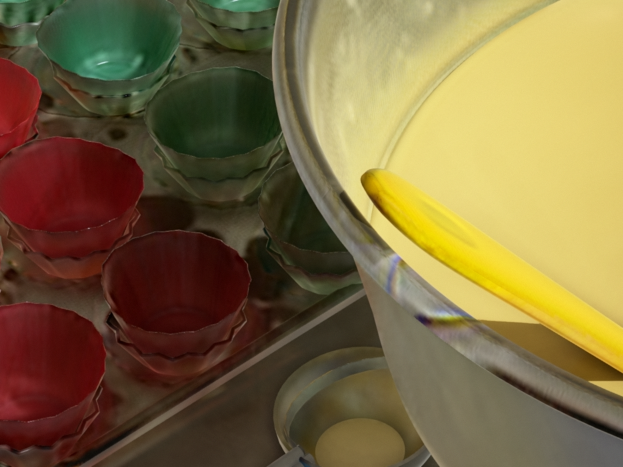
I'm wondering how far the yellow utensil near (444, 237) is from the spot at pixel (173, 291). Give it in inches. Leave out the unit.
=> 7.9
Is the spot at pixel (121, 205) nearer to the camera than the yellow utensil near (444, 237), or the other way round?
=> yellow utensil near (444, 237)
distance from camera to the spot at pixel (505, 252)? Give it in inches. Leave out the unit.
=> 19.7
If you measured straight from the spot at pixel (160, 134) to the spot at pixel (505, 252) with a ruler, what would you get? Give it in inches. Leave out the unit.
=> 8.6
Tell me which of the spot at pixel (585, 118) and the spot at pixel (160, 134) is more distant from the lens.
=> spot at pixel (160, 134)
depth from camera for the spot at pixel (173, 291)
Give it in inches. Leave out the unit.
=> 26.0
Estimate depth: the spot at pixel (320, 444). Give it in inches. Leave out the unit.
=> 24.6
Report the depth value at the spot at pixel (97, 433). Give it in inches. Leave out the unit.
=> 24.8
